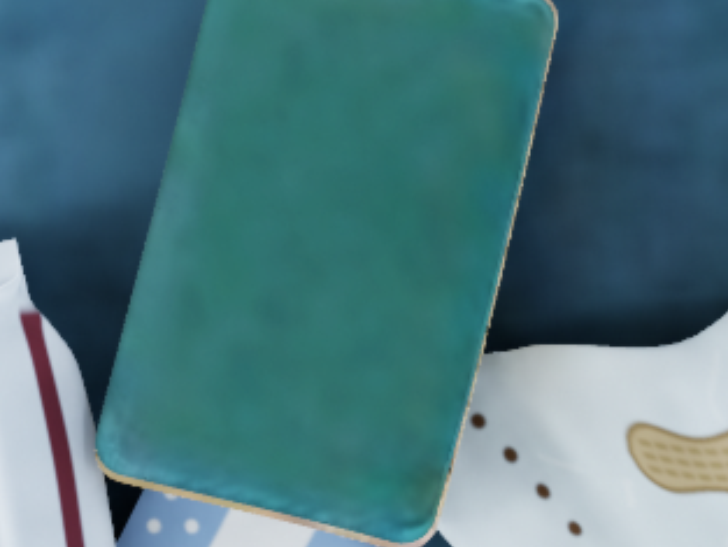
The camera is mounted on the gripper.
dist point (98, 522) to point (136, 150)?
A: 3.4 inches
B: 5.4 inches
C: 8.8 inches
A
Can you tell how far point (722, 10) is from the camera?
A: 28.4 inches
B: 7.1 inches
C: 57.0 inches
D: 14.2 inches
D
In this picture, how far from the camera is point (387, 199)?
A: 6.8 inches
B: 13.0 inches
C: 47.6 inches
D: 24.9 inches
B
Let me know the depth of point (231, 520).
A: 14.3 inches
B: 24.9 inches
C: 43.4 inches
D: 8.2 inches
A
Estimate the camera's range to point (254, 47).
A: 13.2 inches
B: 52.1 inches
C: 103.6 inches
D: 26.2 inches
A
What's the range from the camera to point (10, 45)?
A: 40.7 inches
B: 14.9 inches
C: 9.0 inches
D: 24.6 inches
B
how far away is point (254, 47) from point (10, 45)
A: 5.0 inches
B: 0.9 inches
C: 2.8 inches
D: 1.6 inches
C
